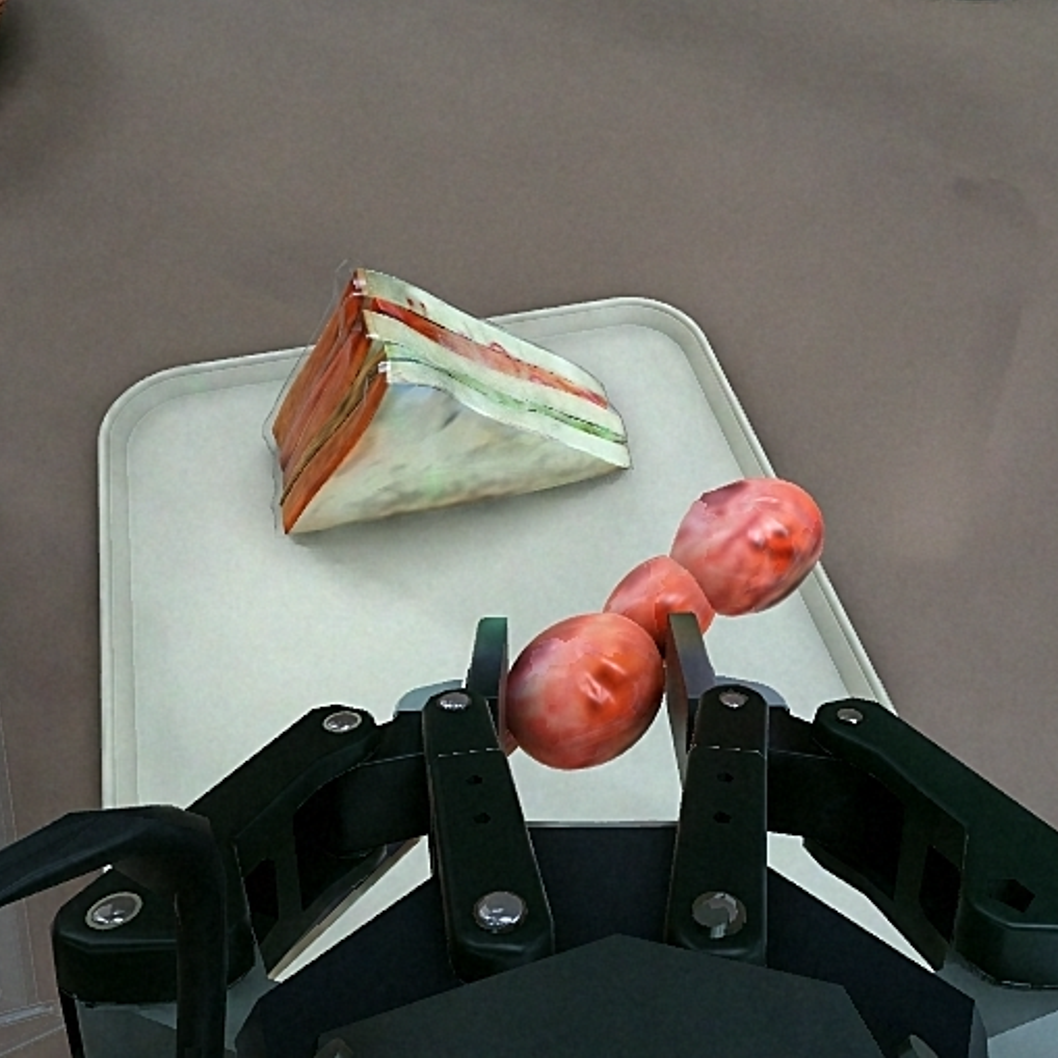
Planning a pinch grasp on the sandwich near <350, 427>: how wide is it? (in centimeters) 12.0
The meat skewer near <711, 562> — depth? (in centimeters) 21.5
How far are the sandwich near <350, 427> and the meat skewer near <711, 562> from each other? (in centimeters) 15.0
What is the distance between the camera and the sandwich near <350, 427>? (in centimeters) 31.4
